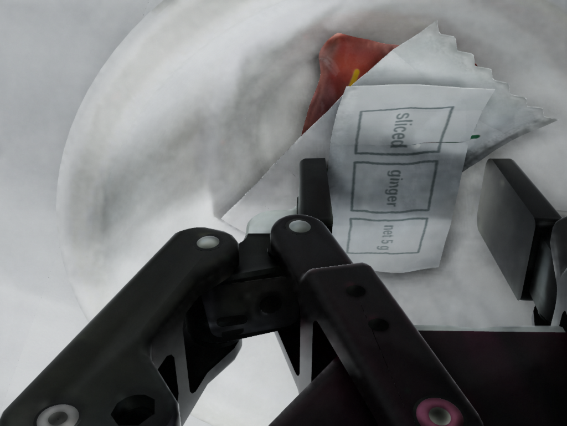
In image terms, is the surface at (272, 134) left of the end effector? Yes.
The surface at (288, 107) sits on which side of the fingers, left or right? left
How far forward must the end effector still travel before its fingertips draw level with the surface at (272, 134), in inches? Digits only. 1.1
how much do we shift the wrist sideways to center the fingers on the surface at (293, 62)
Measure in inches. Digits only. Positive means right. -1.2
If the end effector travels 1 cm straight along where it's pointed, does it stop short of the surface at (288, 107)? Yes.
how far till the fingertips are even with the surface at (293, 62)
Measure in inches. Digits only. 0.8
